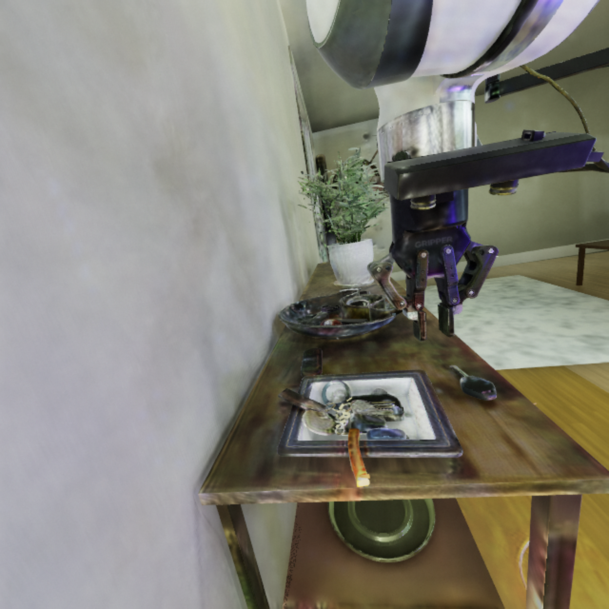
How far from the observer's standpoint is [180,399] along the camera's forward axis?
258 millimetres

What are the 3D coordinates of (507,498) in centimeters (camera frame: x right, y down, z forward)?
(69.3, 66.1, 94.3)

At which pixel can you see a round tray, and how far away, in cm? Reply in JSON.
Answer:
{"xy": [288, 314], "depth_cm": 68.3}

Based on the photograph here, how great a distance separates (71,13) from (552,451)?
51.2 cm

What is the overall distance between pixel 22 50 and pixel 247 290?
1.138 ft

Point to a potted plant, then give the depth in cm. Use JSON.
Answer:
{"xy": [353, 255], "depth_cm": 97.9}

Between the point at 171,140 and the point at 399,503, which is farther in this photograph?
the point at 399,503

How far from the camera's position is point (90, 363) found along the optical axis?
17.5 cm

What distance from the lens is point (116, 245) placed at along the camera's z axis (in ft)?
0.680

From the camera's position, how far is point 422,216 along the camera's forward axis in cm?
26.5

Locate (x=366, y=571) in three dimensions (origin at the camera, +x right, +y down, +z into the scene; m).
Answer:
(0.104, 0.444, 0.460)

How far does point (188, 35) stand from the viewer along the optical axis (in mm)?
378

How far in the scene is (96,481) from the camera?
0.553ft

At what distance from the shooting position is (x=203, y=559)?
0.260 meters

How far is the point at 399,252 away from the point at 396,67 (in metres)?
0.163

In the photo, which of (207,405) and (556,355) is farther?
(556,355)

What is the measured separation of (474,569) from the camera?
43.9 centimetres

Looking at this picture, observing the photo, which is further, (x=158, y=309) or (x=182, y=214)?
(x=182, y=214)

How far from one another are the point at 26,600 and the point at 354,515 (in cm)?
54.9
